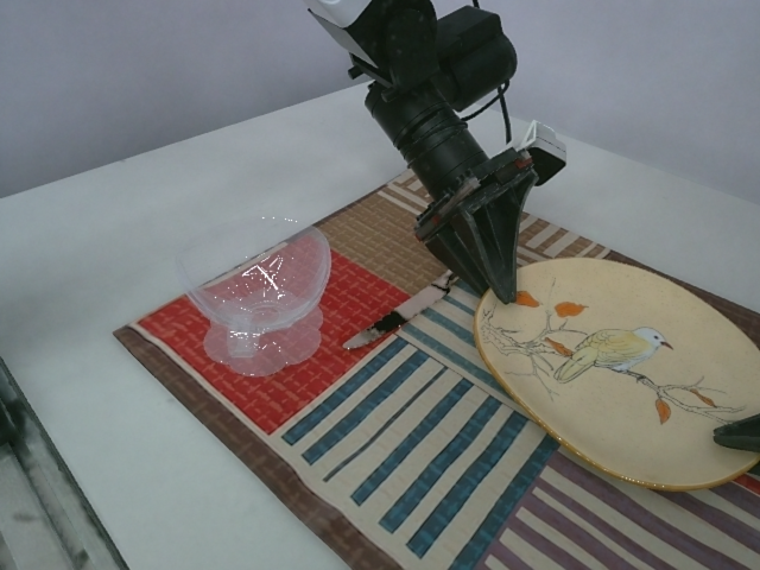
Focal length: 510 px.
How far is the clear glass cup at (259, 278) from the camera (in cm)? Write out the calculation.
Real span ≈ 12.3 cm
Edge pixels: (236, 219), (292, 364)
Span in pixels = √((292 − 236)² + (364 − 219)²) = 155 px
Depth = focal length × real span ÷ span in pixels = 510 × 12.3 ÷ 155 = 40.5 cm
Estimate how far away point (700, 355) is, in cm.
37.6
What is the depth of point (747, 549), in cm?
29.7
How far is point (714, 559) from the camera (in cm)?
29.2
